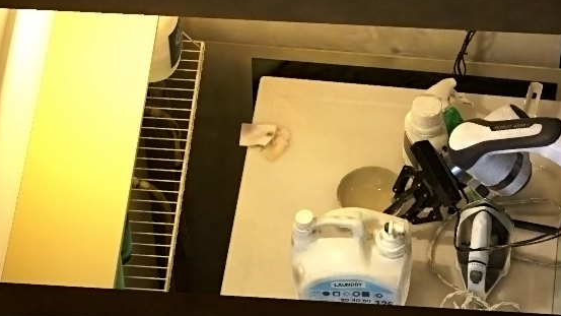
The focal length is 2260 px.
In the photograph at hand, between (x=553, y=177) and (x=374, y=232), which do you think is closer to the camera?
(x=374, y=232)

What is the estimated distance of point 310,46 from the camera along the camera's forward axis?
4905 millimetres

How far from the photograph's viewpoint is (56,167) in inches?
146.67

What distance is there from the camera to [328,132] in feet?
15.54

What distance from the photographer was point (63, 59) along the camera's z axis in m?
3.87

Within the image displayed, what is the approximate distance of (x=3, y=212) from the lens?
3576 mm

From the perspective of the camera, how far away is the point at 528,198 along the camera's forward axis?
4608mm

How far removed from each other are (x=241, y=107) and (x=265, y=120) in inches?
13.02

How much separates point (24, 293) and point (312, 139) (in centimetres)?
209.3

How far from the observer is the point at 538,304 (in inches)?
175.23

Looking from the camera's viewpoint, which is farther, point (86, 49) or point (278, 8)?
point (86, 49)

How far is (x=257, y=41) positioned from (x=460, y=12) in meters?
1.87

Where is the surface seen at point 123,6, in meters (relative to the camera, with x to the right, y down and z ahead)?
(-0.217, -0.208, 3.121)

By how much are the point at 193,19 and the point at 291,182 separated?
465 mm

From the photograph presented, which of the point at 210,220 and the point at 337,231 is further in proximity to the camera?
the point at 210,220

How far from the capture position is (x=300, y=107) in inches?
188.29

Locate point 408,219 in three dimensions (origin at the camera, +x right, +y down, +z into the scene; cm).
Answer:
(25.4, 12.3, 449.8)
